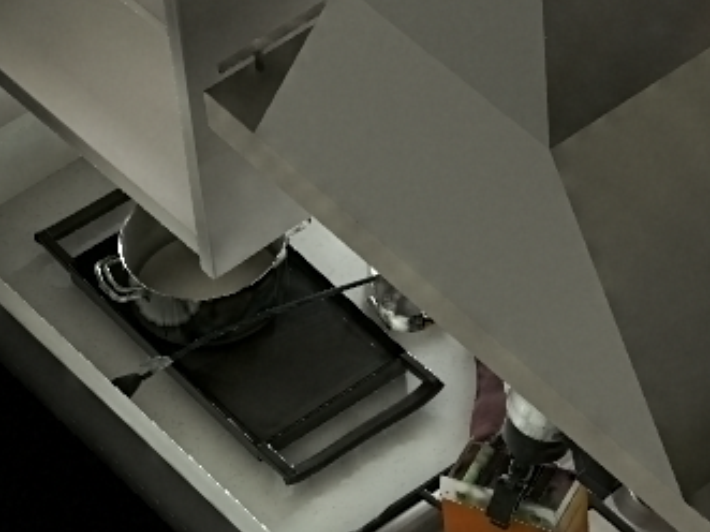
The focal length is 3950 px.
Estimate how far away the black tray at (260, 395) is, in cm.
479.5
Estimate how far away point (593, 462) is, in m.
4.113
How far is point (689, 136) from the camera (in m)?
3.342
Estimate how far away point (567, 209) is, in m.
3.297
